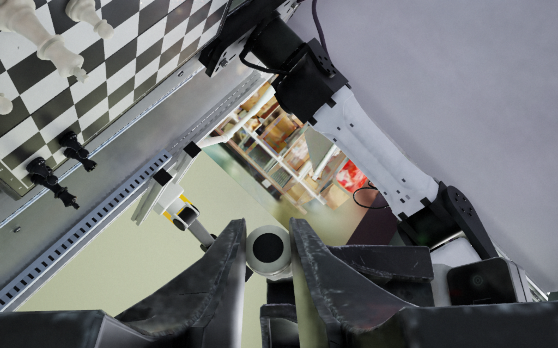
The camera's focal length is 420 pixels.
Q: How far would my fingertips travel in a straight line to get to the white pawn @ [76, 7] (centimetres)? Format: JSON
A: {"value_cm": 16.1}
